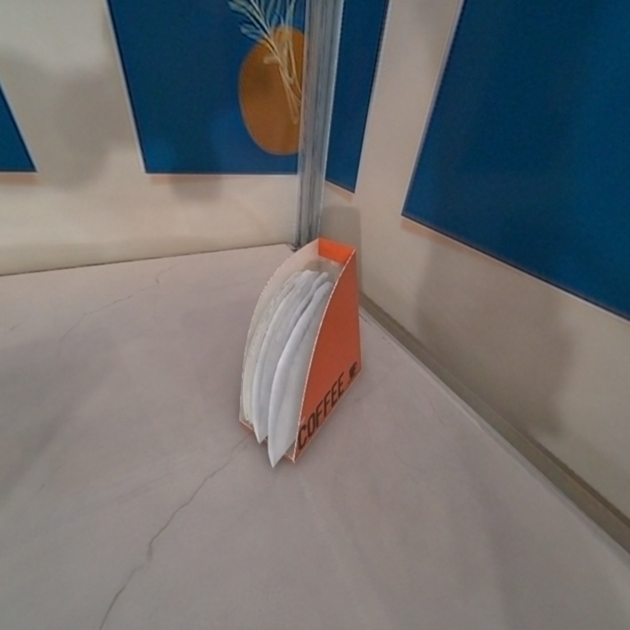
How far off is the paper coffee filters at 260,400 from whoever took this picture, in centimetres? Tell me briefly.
It's roughly 21.1 centimeters from the lens.
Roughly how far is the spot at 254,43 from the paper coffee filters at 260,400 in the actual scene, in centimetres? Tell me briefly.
approx 48.8 centimeters
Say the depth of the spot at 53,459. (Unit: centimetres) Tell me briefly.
20.9 centimeters.
